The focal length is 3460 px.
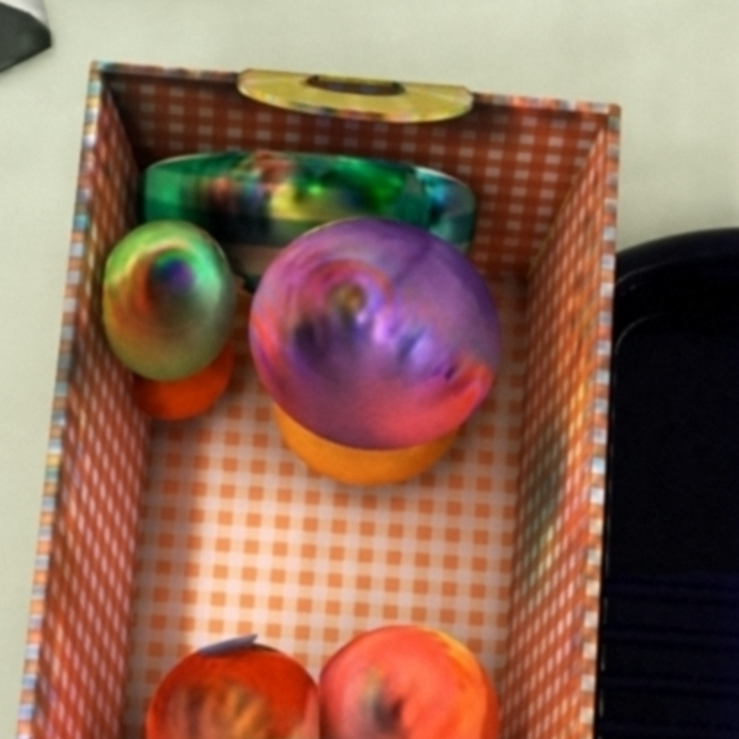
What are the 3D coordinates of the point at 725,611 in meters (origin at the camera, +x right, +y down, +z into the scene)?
(0.125, 0.085, 1.210)

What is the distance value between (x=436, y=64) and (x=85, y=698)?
29.2cm

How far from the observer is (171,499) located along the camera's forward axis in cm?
121.7

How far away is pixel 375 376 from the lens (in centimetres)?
111.4

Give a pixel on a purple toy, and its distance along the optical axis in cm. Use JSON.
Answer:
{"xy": [388, 340], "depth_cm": 111.2}

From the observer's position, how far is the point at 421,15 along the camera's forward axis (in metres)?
1.297

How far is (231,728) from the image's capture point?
1103 mm

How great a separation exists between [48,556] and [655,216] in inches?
11.37

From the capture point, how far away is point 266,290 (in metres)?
1.134

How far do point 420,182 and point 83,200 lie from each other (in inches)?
4.53

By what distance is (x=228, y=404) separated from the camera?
1.231m

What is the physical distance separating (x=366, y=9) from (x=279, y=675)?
29.7cm

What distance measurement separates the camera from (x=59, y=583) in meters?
1.114

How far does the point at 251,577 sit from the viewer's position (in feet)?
3.961

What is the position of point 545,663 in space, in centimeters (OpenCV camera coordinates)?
(5.8, 9.7, 114.3)
